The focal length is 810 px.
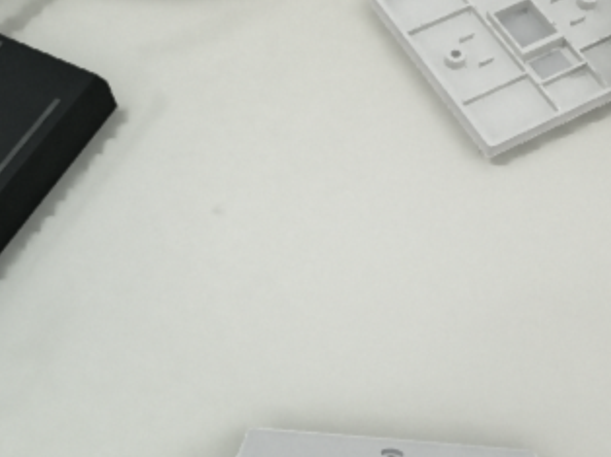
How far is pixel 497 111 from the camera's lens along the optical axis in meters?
0.307

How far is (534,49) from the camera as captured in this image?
12.41 inches

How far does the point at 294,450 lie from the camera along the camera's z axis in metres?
0.226

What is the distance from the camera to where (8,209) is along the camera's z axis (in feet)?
0.942

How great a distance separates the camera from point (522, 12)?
0.332 m
